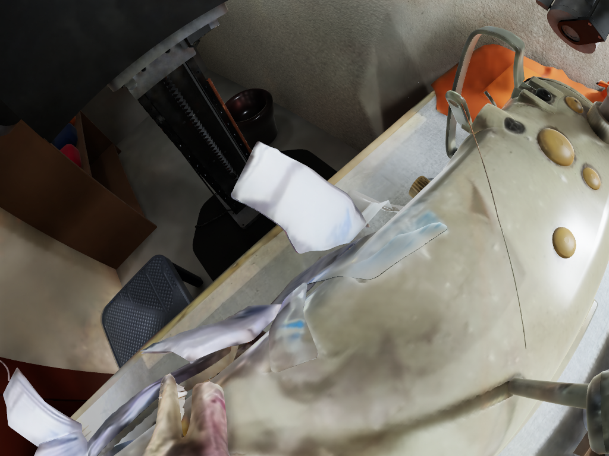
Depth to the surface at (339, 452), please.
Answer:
58mm
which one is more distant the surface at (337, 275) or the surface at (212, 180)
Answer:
The surface at (212, 180)
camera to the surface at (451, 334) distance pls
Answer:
64mm
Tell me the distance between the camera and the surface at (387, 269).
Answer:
78mm
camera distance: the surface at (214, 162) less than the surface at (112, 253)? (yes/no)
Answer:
Yes
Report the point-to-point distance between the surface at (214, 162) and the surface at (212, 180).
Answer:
52mm
